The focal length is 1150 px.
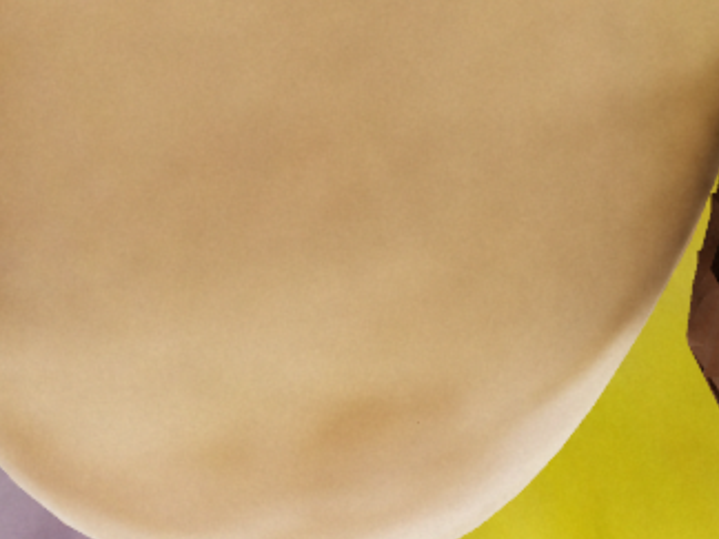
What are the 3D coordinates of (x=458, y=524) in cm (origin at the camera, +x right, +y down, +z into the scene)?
(0.9, 2.3, 10.3)

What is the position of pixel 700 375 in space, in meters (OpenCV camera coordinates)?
(0.059, 0.019, 0.202)

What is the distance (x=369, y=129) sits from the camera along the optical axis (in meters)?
0.062

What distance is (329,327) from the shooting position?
0.232ft

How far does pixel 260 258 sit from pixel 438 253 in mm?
11

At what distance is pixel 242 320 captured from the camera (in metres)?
0.069

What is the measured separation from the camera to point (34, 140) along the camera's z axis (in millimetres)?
62

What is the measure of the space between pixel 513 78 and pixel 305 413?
0.027 meters

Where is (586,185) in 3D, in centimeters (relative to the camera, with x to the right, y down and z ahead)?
(1.4, -0.5, 7.1)

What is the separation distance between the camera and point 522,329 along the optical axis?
0.077m

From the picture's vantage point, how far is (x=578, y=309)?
3.15 inches

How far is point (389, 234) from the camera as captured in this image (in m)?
0.067

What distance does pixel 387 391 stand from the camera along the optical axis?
77 mm

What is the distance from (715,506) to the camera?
0.622 ft
